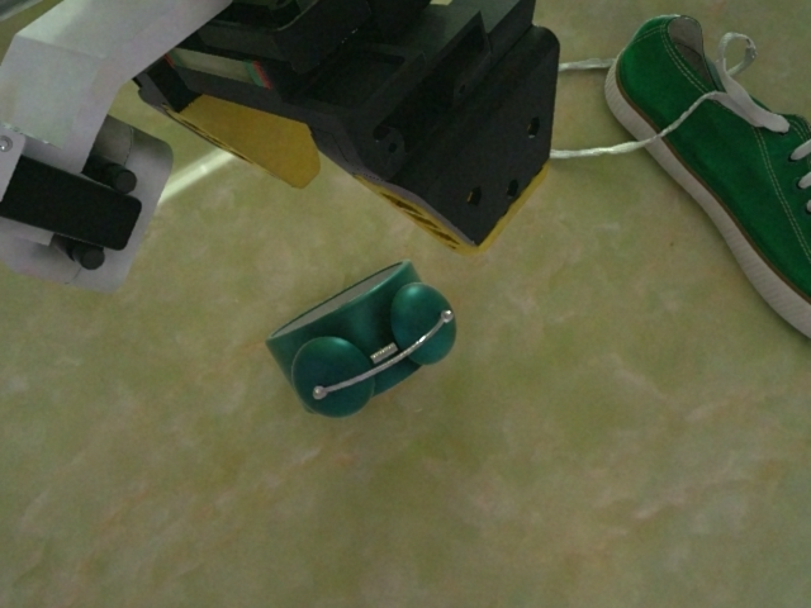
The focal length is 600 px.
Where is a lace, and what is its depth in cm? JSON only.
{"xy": [776, 119], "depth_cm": 34.7}
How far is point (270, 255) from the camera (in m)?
0.37
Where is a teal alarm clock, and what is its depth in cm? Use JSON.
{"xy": [388, 324], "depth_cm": 28.1}
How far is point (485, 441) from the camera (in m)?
0.36
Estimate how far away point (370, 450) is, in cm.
35.1
